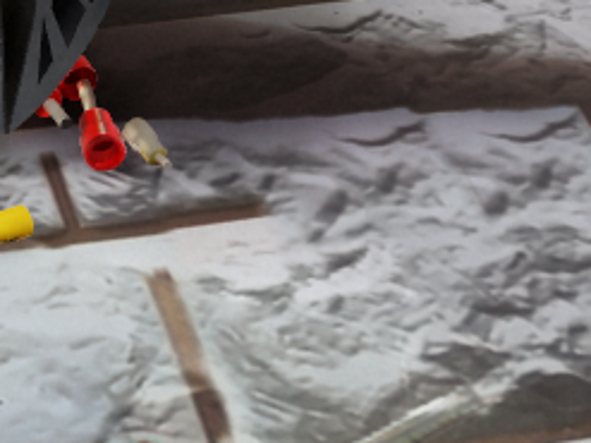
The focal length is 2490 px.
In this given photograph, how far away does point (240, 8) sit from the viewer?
69.1cm

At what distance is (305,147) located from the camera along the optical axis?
64.2cm

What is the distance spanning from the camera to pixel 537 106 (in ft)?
2.17

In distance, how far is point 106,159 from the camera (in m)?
0.63

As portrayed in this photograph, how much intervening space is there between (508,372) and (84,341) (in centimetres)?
9.8

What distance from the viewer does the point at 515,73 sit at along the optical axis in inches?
26.53

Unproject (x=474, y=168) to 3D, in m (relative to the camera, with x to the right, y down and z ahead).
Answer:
(0.046, -0.013, 0.639)

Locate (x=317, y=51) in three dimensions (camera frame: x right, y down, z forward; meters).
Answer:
(0.006, -0.046, 0.677)

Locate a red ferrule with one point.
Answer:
(99, 130)

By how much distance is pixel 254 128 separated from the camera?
64.7 centimetres

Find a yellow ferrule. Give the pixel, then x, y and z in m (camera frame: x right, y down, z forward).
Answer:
(20, 223), at (-0.067, 0.001, 0.601)

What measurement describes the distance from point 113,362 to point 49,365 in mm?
15

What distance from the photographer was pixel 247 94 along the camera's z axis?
65.9cm

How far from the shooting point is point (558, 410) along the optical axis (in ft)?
1.86
